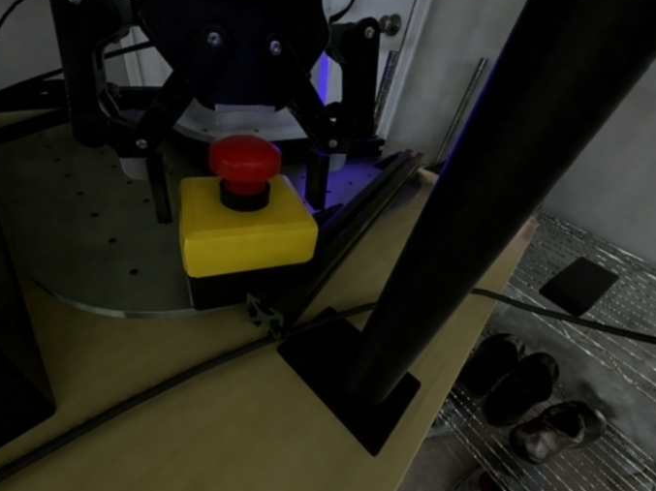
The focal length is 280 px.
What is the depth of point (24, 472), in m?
0.11
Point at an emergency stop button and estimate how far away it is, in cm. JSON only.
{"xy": [231, 235], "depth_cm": 13.9}
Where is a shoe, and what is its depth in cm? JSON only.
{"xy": [544, 432], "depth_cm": 63.9}
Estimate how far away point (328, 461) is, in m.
0.12
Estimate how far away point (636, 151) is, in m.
0.63
